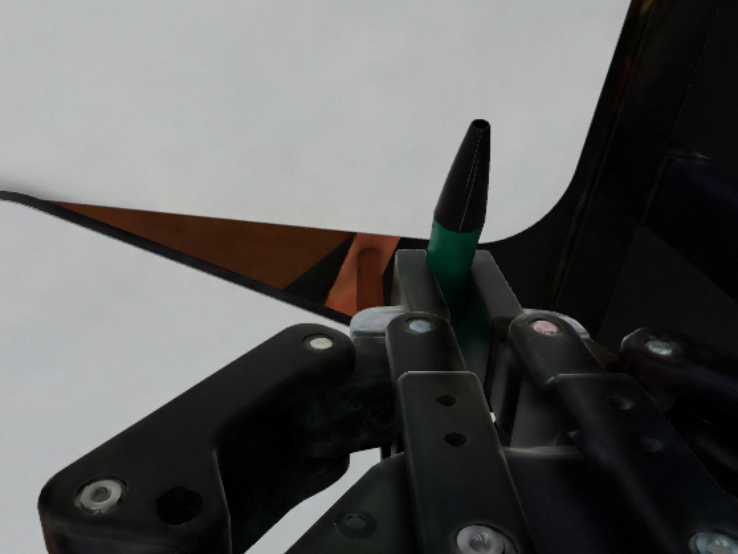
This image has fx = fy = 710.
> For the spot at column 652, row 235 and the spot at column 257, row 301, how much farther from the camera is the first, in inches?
28.2
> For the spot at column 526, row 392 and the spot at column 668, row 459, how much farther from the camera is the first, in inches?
1.2
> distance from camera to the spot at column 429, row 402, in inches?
3.9
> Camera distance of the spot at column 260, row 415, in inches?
4.1
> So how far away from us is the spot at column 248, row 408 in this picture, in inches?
4.0
